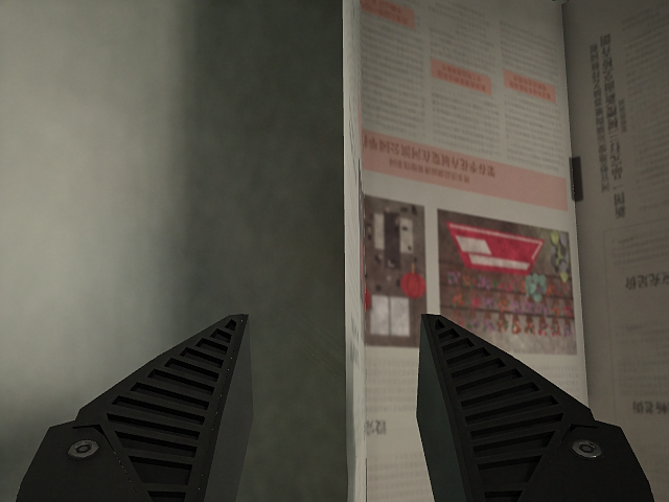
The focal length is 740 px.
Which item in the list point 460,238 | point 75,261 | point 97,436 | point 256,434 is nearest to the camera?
point 97,436

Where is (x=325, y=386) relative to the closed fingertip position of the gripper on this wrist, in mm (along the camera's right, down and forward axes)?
(-4, 37, 173)

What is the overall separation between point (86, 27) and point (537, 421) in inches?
9.97

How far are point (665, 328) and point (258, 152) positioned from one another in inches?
9.70

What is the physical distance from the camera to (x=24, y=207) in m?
0.278

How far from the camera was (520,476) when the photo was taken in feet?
0.381

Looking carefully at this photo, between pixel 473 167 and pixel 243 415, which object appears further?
pixel 473 167

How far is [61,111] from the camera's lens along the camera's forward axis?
0.292 meters

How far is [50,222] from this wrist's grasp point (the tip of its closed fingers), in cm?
16.2

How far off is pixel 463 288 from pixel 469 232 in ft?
0.106

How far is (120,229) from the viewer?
298 mm

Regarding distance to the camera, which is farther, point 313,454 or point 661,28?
point 661,28

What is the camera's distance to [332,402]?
0.343 meters

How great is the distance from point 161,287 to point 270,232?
59 millimetres

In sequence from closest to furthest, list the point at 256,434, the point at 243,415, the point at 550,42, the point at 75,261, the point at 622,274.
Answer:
1. the point at 243,415
2. the point at 75,261
3. the point at 256,434
4. the point at 622,274
5. the point at 550,42

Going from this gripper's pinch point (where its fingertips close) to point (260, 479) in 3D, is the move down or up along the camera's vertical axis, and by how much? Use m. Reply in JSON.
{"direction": "down", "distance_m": 0.072}

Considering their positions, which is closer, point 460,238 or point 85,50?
point 85,50

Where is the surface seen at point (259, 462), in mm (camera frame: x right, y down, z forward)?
(-32, 91, 317)

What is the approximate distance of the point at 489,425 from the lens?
0.126 m

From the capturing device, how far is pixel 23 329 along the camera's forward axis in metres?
0.271

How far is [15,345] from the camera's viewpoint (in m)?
0.269

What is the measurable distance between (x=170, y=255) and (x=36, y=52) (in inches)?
3.76

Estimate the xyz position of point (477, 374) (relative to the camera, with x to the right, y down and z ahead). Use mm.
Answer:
(27, 24, 141)

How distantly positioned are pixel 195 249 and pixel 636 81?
28.9 cm

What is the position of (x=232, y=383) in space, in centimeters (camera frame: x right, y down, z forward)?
(-2.0, 2.5, 14.1)

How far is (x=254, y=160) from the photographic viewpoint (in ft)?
1.113

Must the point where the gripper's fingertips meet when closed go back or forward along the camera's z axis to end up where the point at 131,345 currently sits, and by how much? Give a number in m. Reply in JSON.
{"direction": "forward", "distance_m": 0.124}
